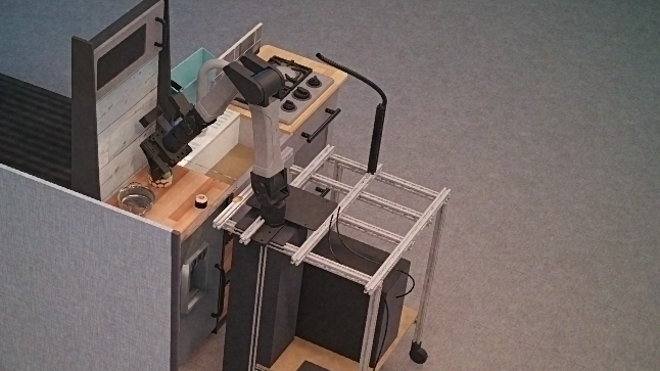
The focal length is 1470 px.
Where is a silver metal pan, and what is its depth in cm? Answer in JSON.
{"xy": [133, 201], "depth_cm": 382.3}
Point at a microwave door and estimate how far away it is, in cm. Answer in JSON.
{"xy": [107, 72], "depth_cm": 355.7}
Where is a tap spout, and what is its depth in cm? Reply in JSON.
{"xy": [201, 70], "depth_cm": 396.6}
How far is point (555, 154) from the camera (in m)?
5.104
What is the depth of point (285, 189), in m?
3.672
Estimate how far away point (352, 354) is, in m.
3.924
